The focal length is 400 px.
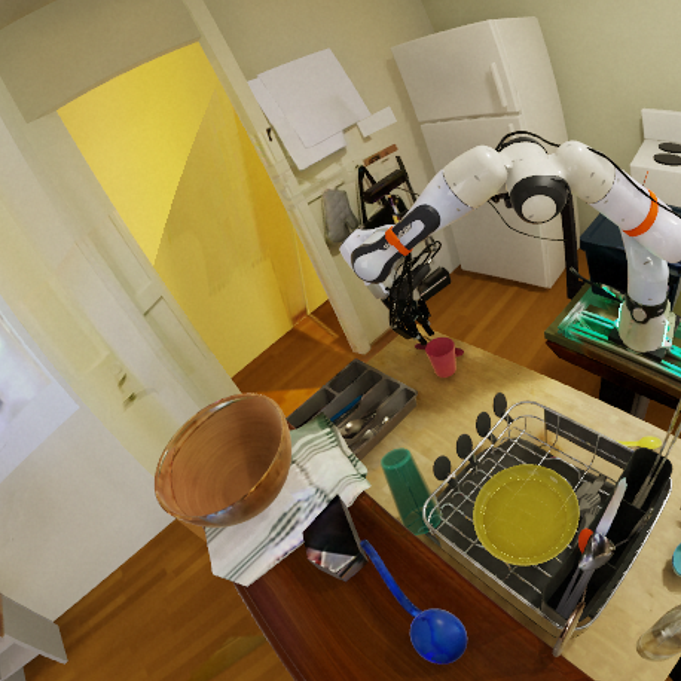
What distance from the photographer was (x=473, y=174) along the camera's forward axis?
70.5cm

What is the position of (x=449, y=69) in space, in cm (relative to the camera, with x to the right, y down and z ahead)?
(62.2, -149.0, 181.0)

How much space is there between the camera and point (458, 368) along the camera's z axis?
103.0cm

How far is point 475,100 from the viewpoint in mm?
1852

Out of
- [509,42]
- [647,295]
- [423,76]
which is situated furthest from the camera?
[423,76]

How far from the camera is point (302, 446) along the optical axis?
79.0cm

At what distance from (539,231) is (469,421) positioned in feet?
5.692

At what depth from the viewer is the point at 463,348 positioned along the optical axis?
108.0 centimetres

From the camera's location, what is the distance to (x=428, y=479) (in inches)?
31.71

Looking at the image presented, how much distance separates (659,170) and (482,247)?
1324 millimetres

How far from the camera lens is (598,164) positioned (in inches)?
24.10

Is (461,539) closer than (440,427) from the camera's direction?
Yes

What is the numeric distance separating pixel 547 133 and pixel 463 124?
0.529m

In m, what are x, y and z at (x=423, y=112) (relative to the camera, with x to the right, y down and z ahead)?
(0.521, -1.393, 2.155)

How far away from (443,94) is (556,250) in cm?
119.8

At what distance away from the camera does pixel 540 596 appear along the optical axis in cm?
51.7

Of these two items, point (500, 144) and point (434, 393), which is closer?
point (500, 144)
